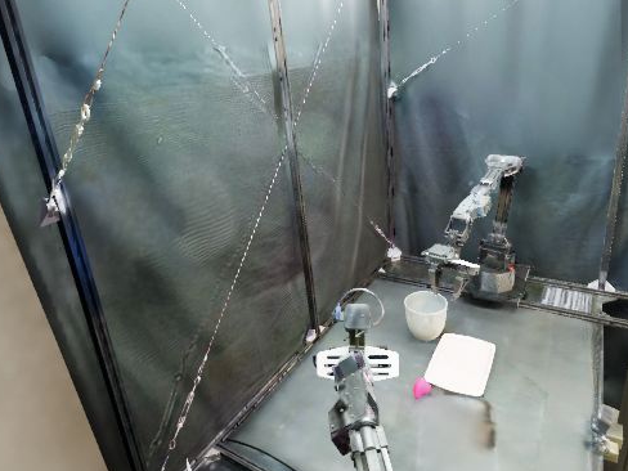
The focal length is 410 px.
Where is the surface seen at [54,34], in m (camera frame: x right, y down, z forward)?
(-0.375, -0.293, 0.600)

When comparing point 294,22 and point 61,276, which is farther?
point 294,22

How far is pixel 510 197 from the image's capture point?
1301 mm

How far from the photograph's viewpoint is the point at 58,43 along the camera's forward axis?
0.606 meters

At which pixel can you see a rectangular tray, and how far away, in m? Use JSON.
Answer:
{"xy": [460, 375], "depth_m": 1.084}

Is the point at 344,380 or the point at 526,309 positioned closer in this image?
the point at 344,380

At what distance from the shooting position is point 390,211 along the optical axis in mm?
1658

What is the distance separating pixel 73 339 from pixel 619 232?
1.488m

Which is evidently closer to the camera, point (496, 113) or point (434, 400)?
point (434, 400)

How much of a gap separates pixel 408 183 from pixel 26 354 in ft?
4.632

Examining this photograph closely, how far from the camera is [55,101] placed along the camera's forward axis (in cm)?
61.8

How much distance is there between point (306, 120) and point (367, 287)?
27.19 inches

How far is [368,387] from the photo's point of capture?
616mm

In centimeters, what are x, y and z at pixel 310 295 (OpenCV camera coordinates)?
(-0.7, 17.5, 122.2)

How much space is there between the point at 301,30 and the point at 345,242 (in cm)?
68.6

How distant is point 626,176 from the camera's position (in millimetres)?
1196

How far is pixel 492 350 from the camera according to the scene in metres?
1.138

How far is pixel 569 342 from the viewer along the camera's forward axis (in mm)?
1144
